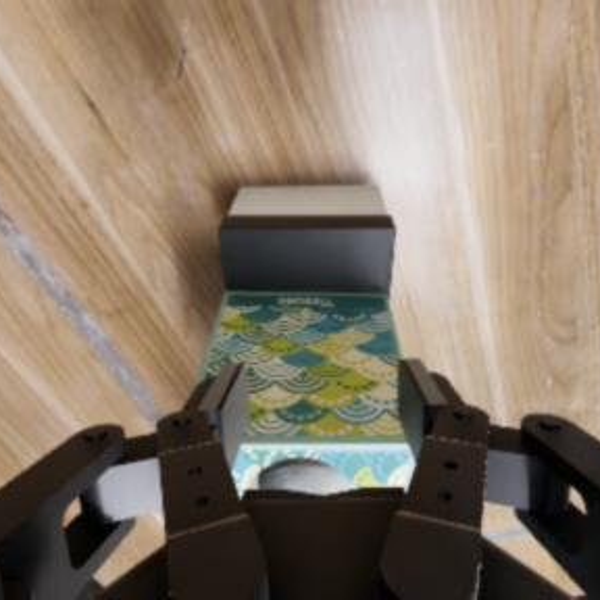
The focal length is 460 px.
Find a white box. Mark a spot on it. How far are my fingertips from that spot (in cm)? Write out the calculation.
Where the fingertips would meet: at (322, 391), depth ≈ 15.4 cm
White box: at (334, 198), depth ≈ 33.1 cm
Ahead = object depth - fingertip depth = 33.1 - 15.4 = 17.7 cm
Right of the fingertips ≈ 0.9 cm
Down from the fingertips ≈ -10.4 cm
Straight-line distance = √(ahead² + right² + down²) = √(17.7² + 0.9² + (-10.4)²) = 20.5 cm
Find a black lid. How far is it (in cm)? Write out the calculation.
Pixel: (317, 259)
Edges: (220, 257), (393, 257)
Span in pixels = 393 - 220 = 173 px
Actual span ≈ 11.3 cm
Depth = focal length × actual span / span in pixels = 460 × 11.3 / 173 = 30.0 cm
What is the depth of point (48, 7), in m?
0.291
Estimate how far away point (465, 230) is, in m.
0.378
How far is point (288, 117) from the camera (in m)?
0.329
